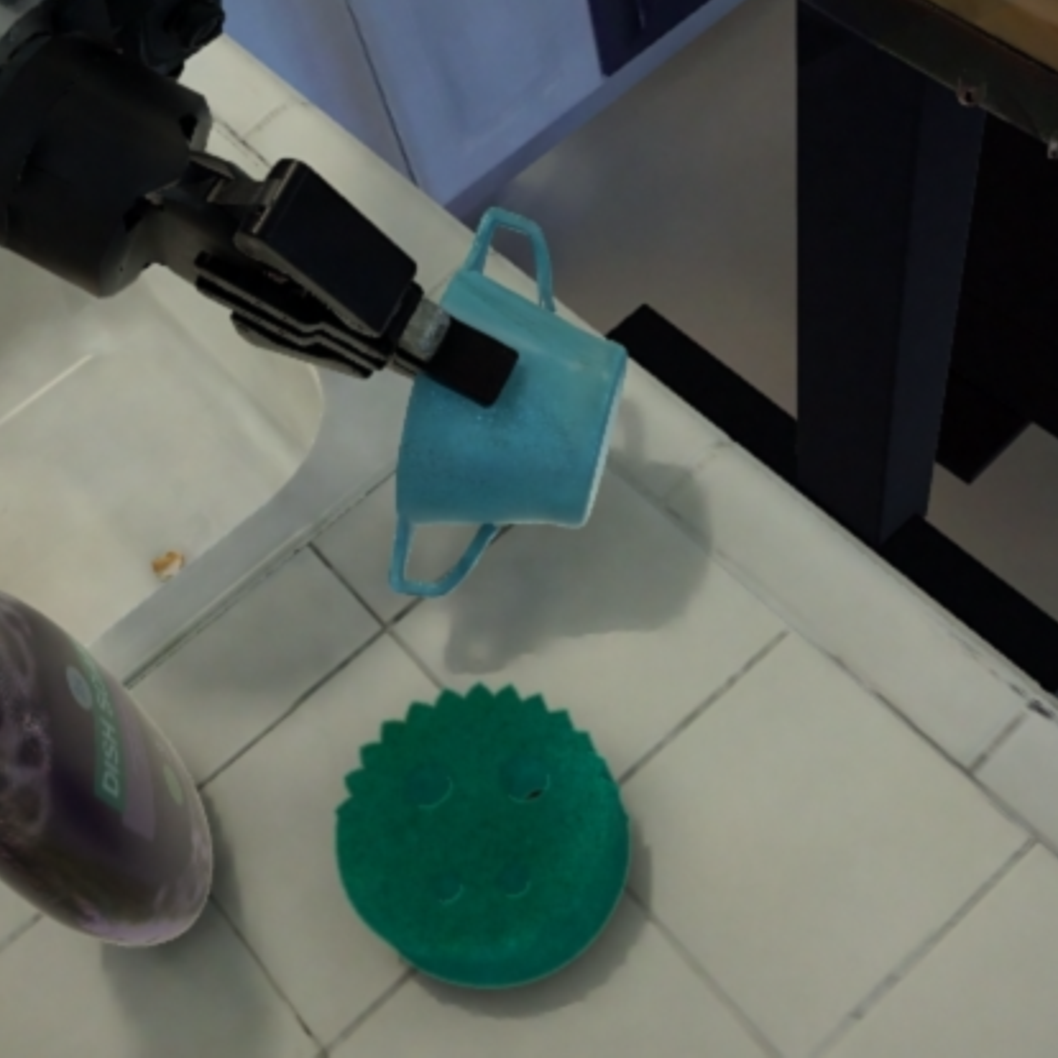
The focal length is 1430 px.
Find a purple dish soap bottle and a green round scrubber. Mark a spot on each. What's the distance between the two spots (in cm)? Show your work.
Purple dish soap bottle: pixel (26, 714), depth ≈ 40.7 cm
Green round scrubber: pixel (453, 762), depth ≈ 48.7 cm
Difference across the image ≈ 12.0 cm
Depth difference = 48.7 - 40.7 = 8.0 cm
Straight-line distance = sqrt(difference across the image^2 + depth difference^2) = sqrt(12.0^2 + 8.0^2) = 14.4 cm
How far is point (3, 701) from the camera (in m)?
0.398
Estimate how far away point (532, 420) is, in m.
0.485
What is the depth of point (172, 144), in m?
0.437
